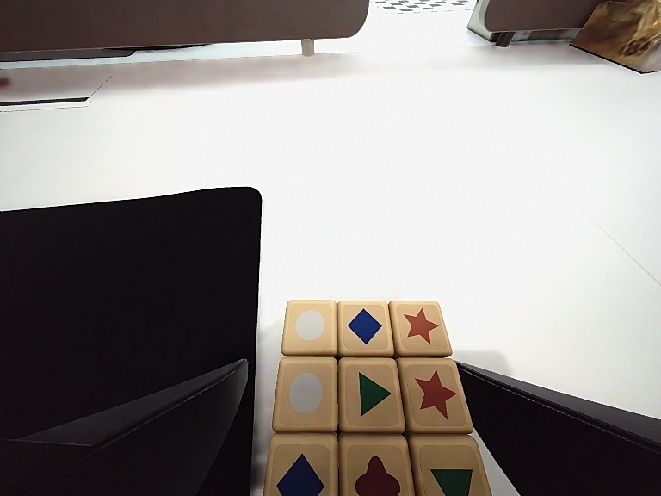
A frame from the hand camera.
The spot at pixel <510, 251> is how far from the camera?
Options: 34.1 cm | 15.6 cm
15.6 cm
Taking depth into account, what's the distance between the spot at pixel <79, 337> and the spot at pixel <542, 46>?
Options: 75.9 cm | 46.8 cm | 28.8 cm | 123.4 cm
75.9 cm
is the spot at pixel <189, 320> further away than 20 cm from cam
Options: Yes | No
No
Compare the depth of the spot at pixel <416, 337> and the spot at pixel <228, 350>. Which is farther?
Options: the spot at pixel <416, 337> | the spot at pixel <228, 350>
the spot at pixel <228, 350>
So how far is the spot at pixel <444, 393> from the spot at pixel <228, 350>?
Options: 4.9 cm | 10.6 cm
10.6 cm
